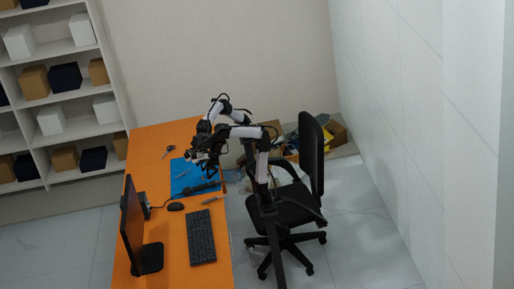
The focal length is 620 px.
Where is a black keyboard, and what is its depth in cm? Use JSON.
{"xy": [200, 241], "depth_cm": 322.4}
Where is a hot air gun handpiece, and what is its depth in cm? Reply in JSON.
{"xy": [206, 185], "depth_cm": 363.4}
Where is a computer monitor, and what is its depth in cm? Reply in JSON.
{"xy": [150, 259], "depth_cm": 318.0}
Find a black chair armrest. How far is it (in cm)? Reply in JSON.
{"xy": [283, 199], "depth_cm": 359.0}
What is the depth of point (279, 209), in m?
3.859
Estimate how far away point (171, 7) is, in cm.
491.1
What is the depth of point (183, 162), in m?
3.947
